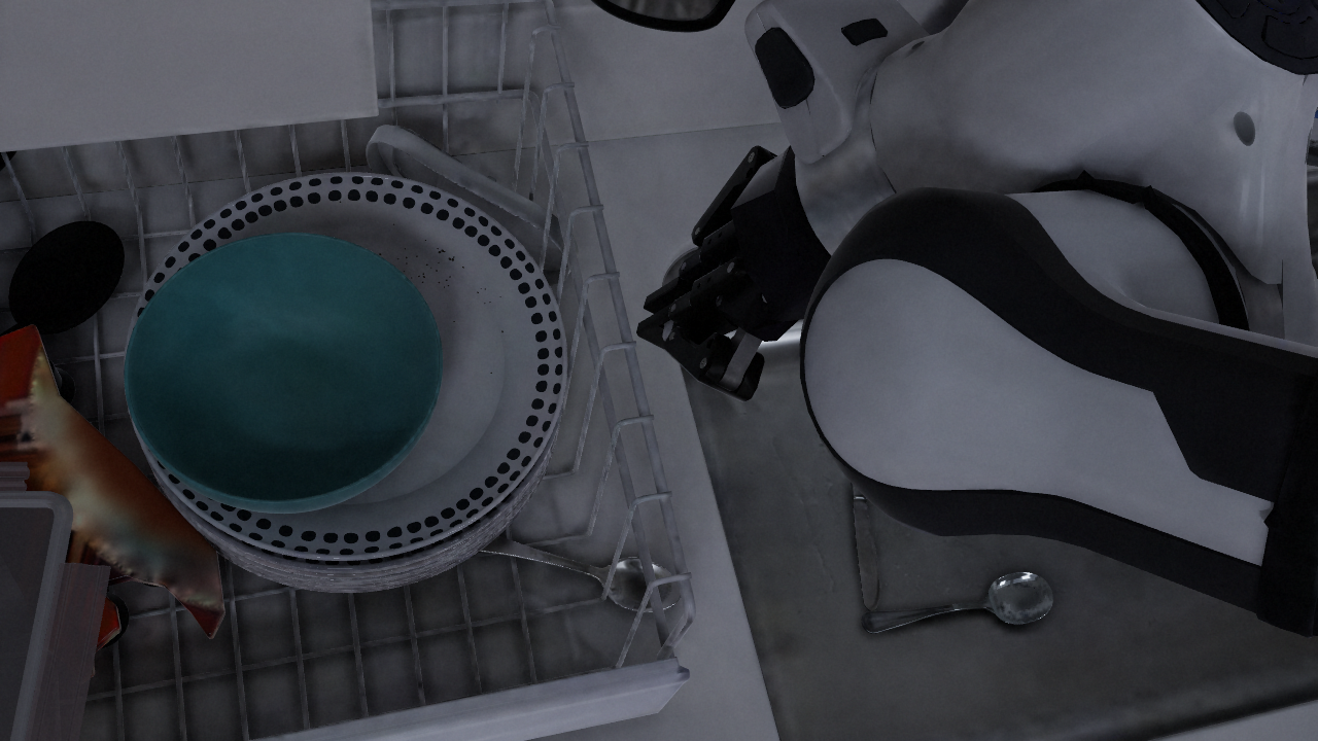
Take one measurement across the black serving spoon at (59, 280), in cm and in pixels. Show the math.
Actual size ≈ 6.6 cm
Edge pixels: (14, 272), (113, 291)
Apparent size = sqrt((113 - 14)^2 + (291 - 272)^2) = 101 px
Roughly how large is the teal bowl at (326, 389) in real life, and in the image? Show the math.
Actual size ≈ 17.4 cm
Edge pixels: (123, 373), (442, 373)
Apparent size = 442 - 123 = 319 px
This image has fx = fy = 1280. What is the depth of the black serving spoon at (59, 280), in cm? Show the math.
Distance = focal length * actual size / apparent size = 1280 * 6.6 / 101 = 83.6 cm
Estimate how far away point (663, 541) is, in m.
0.861
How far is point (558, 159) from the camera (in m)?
0.769
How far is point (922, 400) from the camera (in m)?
0.345
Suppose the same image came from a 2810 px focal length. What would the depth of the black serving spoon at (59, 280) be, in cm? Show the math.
Distance = focal length * actual size / apparent size = 2810 * 6.6 / 101 = 183.6 cm
